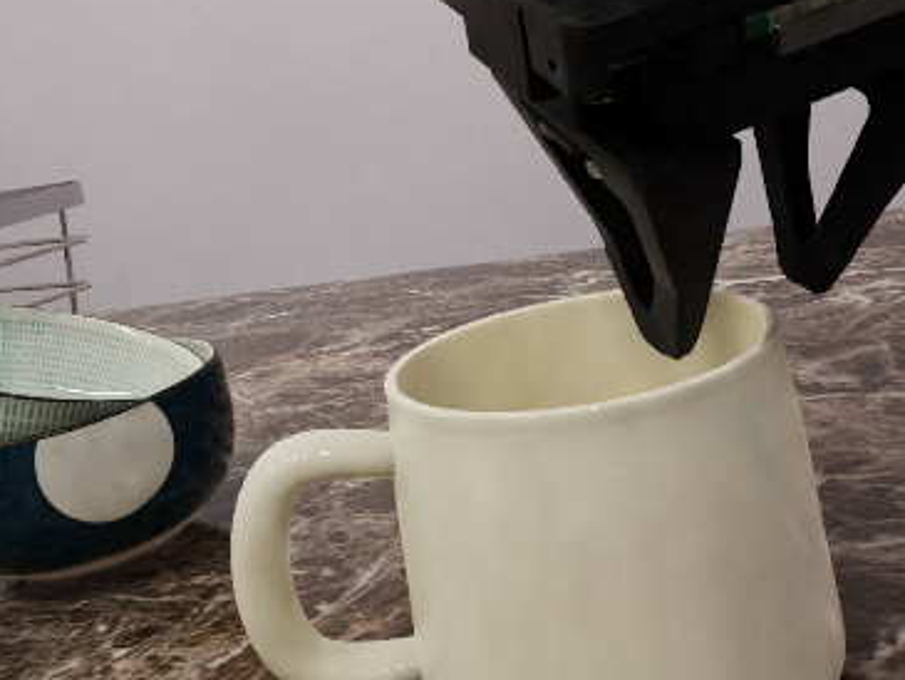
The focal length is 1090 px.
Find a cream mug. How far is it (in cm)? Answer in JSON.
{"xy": [658, 564], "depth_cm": 21.0}
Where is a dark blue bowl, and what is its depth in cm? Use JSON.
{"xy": [125, 477], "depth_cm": 34.8}
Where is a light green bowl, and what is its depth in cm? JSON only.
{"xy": [38, 358], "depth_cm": 43.0}
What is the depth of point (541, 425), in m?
0.207
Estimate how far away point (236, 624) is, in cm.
32.8
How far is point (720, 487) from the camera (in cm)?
21.2
